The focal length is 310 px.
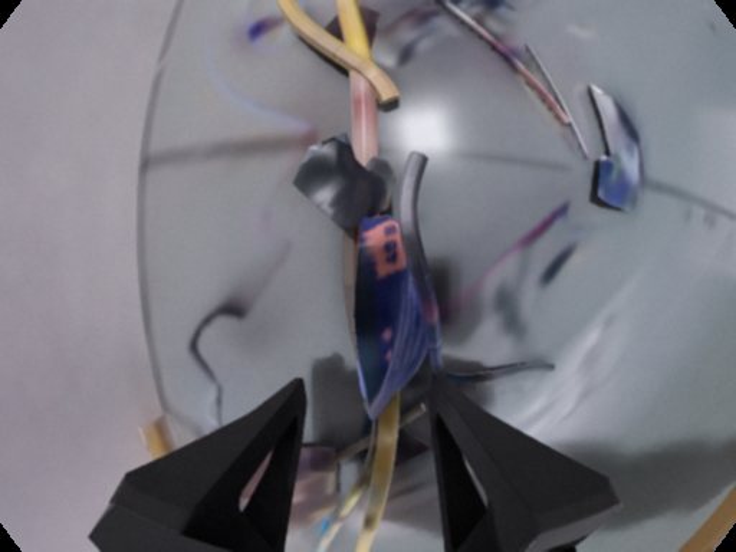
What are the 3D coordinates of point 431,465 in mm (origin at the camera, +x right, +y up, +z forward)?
(43, -128, 176)

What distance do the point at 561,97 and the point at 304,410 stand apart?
19.1 cm

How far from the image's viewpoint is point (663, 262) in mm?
123

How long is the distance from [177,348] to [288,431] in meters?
0.148

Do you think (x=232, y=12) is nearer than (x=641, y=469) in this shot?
Yes

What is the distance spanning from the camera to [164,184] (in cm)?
16.4

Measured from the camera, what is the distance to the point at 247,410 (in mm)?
191

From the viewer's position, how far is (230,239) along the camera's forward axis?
0.164 m

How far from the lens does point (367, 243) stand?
0.324ft

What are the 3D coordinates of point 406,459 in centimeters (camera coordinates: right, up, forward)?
(2.5, -12.1, 17.5)

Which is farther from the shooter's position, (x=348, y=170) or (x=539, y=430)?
(x=539, y=430)

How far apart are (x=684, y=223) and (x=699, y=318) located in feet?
0.241

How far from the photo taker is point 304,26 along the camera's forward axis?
11.9 centimetres

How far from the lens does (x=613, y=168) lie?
4.47 inches

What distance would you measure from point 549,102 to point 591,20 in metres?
0.079

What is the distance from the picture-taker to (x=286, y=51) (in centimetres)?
13.5

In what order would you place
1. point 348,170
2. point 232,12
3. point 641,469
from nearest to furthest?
1. point 348,170
2. point 232,12
3. point 641,469

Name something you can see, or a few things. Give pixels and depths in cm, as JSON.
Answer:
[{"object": "dark irregular scrap", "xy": [344, 206], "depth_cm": 10.0}]
